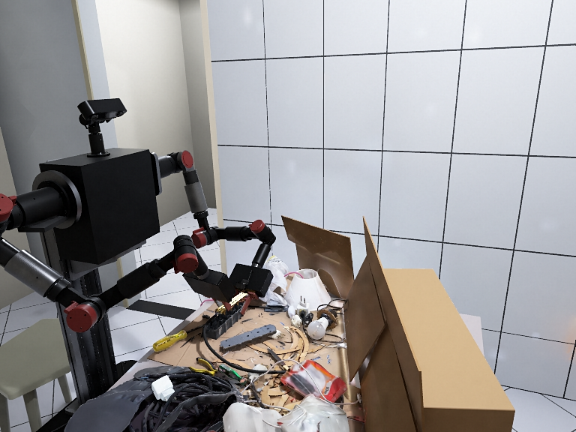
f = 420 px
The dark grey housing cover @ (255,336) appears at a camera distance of 125.4 centimeters.
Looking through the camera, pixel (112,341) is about 261.6 centimeters away.
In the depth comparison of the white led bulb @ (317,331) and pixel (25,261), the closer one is pixel (25,261).
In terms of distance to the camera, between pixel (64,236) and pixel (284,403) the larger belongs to pixel (64,236).
